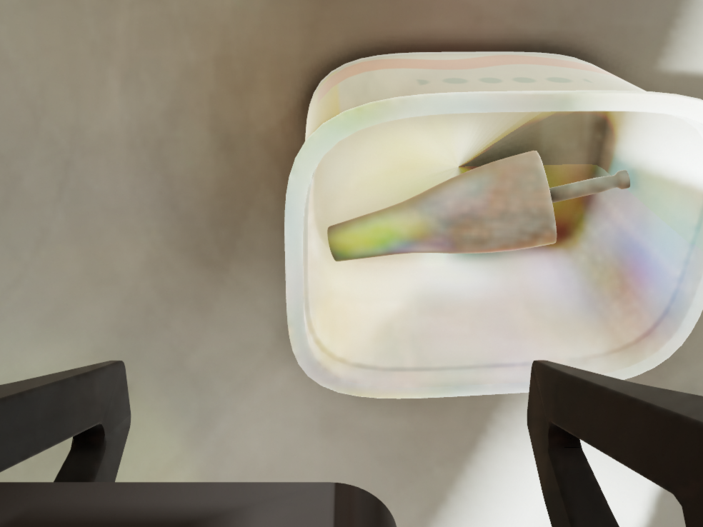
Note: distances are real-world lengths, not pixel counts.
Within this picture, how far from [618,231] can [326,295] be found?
95 millimetres

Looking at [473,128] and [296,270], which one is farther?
[473,128]

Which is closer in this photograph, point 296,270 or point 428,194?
point 296,270

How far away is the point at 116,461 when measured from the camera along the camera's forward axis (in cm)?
13.6

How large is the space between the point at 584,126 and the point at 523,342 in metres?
0.072

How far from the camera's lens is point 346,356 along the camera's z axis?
0.674 feet

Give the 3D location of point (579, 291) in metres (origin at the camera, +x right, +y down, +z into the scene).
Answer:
(0.074, 0.009, 0.234)

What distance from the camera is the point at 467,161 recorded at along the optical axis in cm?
23.3

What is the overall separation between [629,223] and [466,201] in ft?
0.173

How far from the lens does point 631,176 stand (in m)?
0.220

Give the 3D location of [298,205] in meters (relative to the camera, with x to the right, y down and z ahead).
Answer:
(-0.012, -0.014, 0.168)

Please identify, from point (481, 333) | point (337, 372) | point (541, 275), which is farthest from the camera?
point (541, 275)

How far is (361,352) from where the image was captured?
20.9 centimetres

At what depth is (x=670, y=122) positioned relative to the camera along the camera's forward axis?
0.629ft

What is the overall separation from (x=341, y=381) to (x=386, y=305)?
0.038 metres

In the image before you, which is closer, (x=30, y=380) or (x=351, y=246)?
(x=30, y=380)

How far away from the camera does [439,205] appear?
21.9 centimetres

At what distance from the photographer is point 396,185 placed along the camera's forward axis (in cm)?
23.5

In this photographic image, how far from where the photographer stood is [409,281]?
0.788 feet

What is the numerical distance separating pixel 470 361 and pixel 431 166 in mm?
64

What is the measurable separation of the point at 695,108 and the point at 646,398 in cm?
9.8

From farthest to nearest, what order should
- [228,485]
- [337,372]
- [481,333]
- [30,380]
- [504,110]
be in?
[481,333] → [337,372] → [504,110] → [30,380] → [228,485]

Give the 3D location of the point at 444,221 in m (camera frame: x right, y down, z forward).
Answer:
(0.028, -0.013, 0.218)
